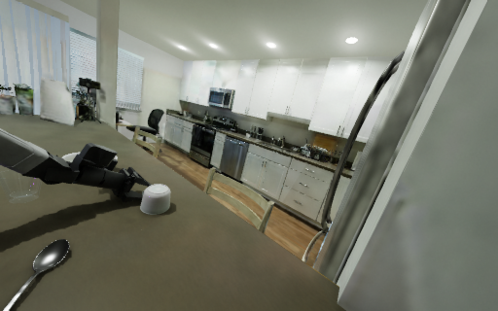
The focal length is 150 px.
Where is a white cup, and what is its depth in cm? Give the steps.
Pixel: (156, 203)
Edges: (155, 183), (155, 214)
Size in the image = 214 − 183 = 31 px
Actual size ≈ 10.4 cm
Distance = focal length × actual size / size in the image = 150 × 10.4 / 31 = 50.3 cm
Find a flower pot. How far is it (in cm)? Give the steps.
Pixel: (25, 96)
Edges: (23, 83), (23, 115)
Size in the image = 115 − 83 = 32 px
Actual size ≈ 24.4 cm
Distance = focal length × actual size / size in the image = 150 × 24.4 / 32 = 114.4 cm
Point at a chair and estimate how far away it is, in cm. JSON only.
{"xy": [140, 132], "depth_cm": 153.8}
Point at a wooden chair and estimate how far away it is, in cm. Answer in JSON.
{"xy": [249, 212], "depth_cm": 83.2}
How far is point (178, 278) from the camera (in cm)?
34.3
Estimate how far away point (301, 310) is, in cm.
33.8
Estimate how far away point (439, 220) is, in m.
0.268
